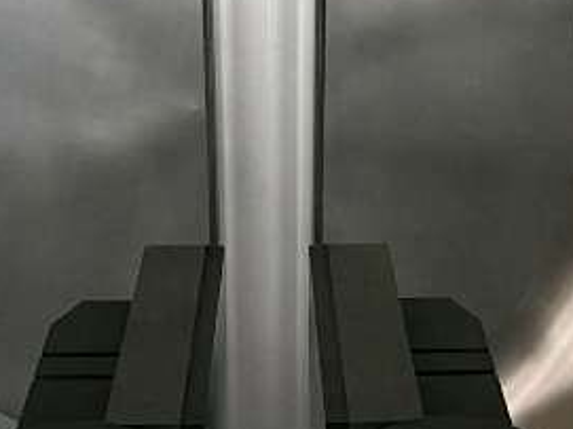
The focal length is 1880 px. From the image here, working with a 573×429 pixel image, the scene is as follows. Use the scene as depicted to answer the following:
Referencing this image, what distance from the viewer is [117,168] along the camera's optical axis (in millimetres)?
230

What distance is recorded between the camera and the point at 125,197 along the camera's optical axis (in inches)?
9.12

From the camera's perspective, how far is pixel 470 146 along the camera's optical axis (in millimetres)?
230

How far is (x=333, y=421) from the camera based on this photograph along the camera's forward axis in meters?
0.125

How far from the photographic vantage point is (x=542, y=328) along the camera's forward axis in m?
0.238

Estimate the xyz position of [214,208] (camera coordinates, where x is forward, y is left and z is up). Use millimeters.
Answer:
(155, 6, 1)

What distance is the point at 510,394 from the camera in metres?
0.241

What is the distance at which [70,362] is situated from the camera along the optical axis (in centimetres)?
14.4

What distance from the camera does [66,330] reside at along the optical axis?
0.150m

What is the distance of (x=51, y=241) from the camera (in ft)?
0.767
